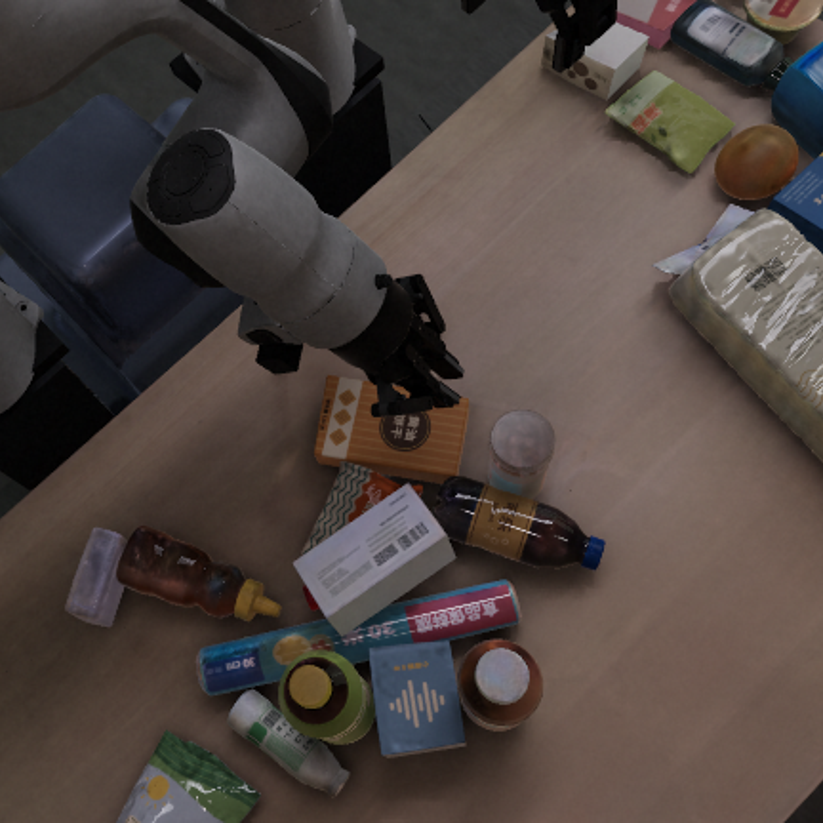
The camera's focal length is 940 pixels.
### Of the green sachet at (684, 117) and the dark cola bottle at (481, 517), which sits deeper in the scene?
green sachet

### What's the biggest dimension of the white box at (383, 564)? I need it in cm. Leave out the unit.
12.5

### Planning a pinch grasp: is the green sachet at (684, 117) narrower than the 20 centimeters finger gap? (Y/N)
Y.

